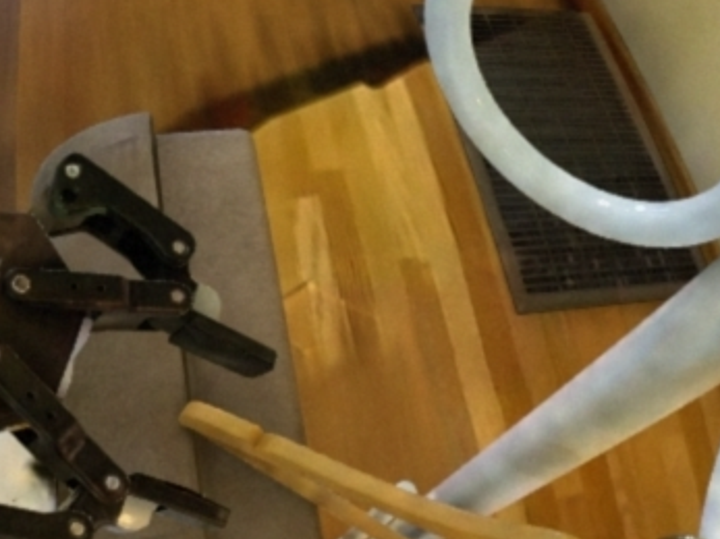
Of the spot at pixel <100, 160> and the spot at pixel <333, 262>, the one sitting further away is the spot at pixel <333, 262>.
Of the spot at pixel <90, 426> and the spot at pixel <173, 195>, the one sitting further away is the spot at pixel <173, 195>.
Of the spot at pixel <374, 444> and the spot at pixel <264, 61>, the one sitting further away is the spot at pixel <264, 61>.
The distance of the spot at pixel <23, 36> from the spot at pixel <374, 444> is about 106.9 centimetres.
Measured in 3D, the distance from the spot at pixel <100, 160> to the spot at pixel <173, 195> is 5.9 centimetres.
